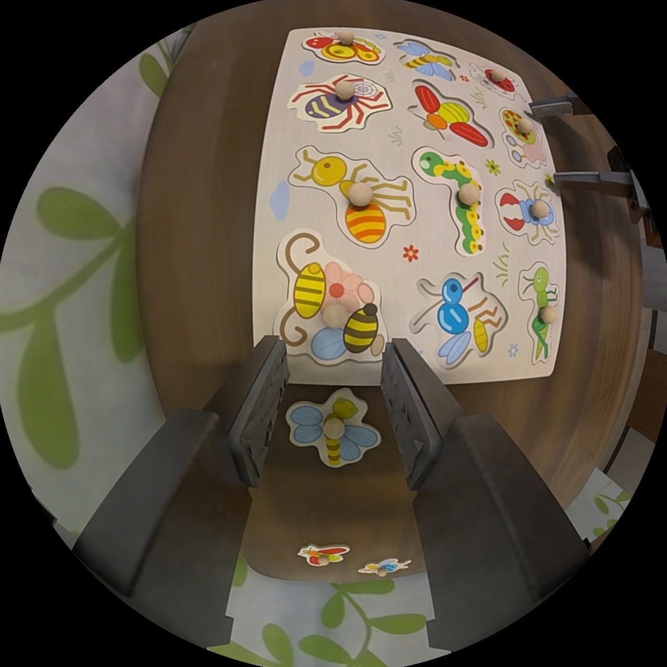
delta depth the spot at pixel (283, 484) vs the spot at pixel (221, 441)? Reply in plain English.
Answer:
Close to 13.0 centimeters.
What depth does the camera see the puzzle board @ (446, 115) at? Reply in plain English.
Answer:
That's 9.7 centimeters.
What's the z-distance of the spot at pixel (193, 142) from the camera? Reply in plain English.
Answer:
Maybe 10.6 centimeters.
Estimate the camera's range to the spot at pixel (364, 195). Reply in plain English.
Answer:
Roughly 9.8 centimeters.
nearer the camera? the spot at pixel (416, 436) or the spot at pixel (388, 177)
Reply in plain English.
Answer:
The spot at pixel (416, 436) is nearer.
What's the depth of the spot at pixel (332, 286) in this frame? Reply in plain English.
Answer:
12.0 centimeters.
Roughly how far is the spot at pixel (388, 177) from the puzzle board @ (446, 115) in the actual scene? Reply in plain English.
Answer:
Around 7.8 centimeters.
